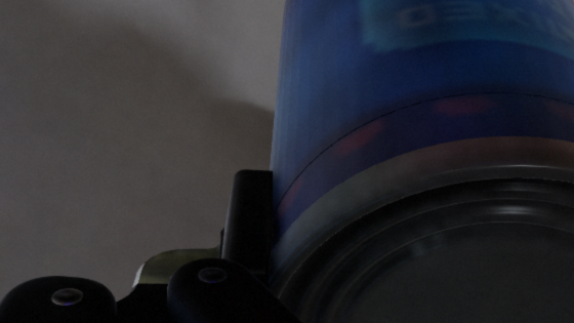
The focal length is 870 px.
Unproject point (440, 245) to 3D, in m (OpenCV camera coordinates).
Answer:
(0.022, 0.012, 0.126)

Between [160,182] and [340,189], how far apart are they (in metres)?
0.26

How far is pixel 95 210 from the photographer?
1.083 feet

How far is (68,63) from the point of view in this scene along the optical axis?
37.7 cm

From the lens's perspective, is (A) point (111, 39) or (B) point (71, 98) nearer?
(B) point (71, 98)

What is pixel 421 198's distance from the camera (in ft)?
0.40

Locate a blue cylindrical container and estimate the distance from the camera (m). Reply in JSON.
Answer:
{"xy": [493, 22], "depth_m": 0.149}

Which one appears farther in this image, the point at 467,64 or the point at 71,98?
the point at 71,98

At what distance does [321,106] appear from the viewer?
14.9 cm

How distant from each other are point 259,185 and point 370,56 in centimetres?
2.9

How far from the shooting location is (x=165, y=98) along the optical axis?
16.39 inches

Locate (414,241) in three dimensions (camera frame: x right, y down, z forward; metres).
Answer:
(0.019, 0.012, 0.126)

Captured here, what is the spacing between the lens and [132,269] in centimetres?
32.5

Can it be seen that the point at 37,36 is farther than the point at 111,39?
No

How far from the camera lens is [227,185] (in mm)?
408

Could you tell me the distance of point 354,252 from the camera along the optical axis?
12.8 cm

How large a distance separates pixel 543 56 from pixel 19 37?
27.2 centimetres

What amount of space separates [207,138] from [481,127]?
306 mm
